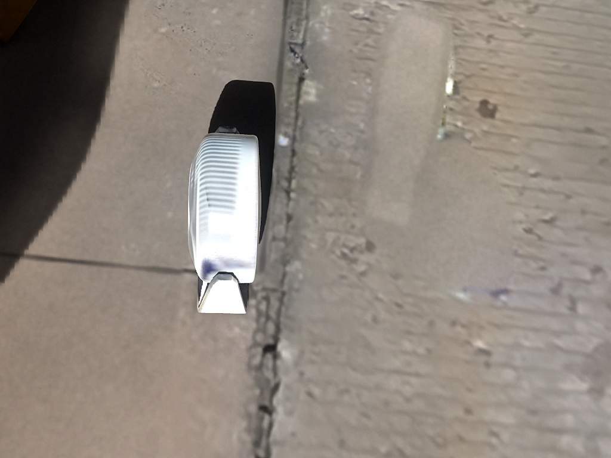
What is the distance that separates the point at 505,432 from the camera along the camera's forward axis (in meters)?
1.310

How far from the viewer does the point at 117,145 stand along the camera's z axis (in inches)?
54.96

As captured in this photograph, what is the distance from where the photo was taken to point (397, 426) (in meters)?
1.296

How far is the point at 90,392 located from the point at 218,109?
0.405 metres

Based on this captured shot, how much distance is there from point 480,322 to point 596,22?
1.627ft

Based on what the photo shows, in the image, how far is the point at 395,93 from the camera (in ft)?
4.799

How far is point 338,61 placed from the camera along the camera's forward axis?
57.93 inches

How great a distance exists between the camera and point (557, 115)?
4.865ft

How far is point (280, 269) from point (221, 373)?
0.152m

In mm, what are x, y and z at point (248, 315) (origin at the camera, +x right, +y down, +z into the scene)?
(-69, 106, 1325)

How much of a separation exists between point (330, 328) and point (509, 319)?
22.9cm

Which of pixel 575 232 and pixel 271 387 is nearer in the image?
pixel 271 387

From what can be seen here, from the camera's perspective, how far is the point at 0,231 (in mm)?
1338

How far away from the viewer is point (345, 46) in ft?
4.861

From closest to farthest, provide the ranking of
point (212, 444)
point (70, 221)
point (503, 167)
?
point (212, 444)
point (70, 221)
point (503, 167)

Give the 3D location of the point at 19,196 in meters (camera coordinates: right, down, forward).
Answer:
(-0.357, -0.041, 1.357)

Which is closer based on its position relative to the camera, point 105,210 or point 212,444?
point 212,444
